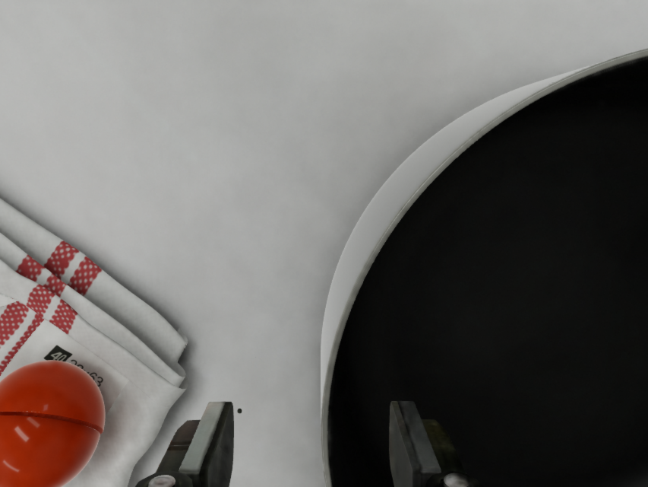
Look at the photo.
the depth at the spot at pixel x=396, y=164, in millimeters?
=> 264 millimeters
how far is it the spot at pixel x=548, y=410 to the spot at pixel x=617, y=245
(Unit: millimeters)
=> 90 millimeters
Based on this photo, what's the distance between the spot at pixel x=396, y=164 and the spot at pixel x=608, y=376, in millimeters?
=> 153 millimeters
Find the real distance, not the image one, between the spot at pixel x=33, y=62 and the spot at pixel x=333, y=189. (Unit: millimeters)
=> 155 millimeters
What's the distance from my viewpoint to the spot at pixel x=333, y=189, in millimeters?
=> 266 millimeters
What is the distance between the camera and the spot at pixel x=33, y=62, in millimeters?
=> 257 millimeters
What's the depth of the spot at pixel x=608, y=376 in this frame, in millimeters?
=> 278 millimeters
